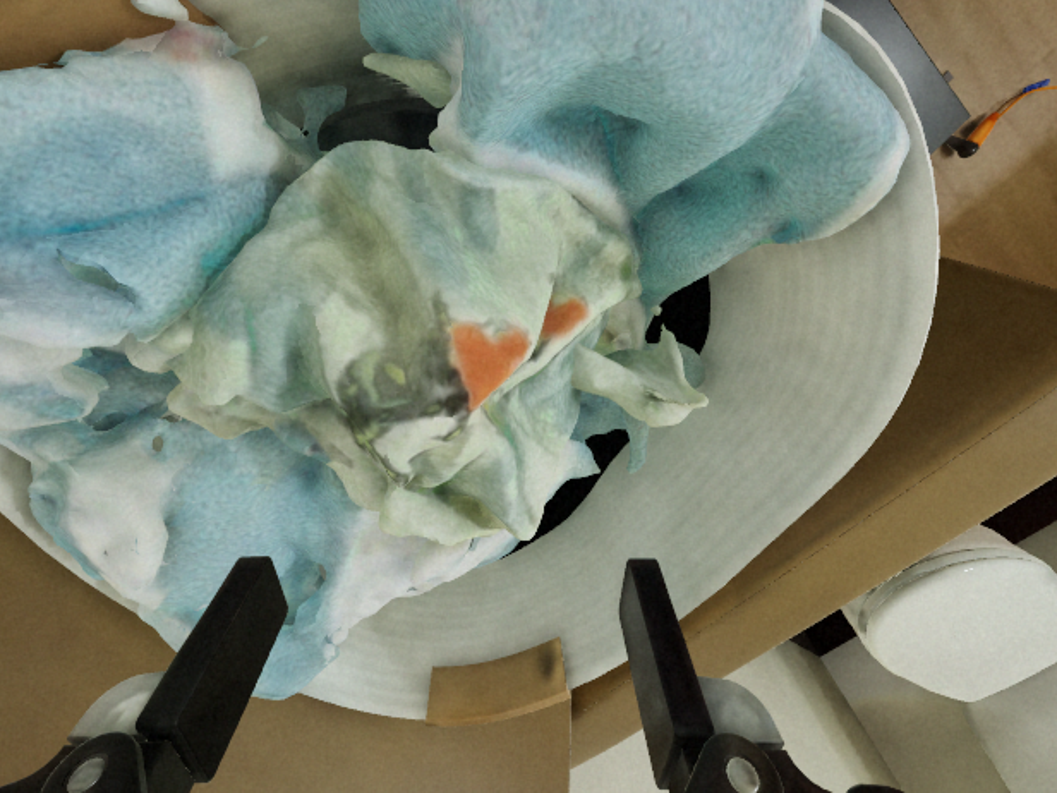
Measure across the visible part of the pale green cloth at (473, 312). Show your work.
Actual size ≈ 15.7 cm
Opposite edges: (362, 507), (550, 180)
Size in the image = √((550 - 362)² + (507 - 180)²) = 377 px
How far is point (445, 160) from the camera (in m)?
0.153
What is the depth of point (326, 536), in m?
0.249
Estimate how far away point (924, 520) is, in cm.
37.1
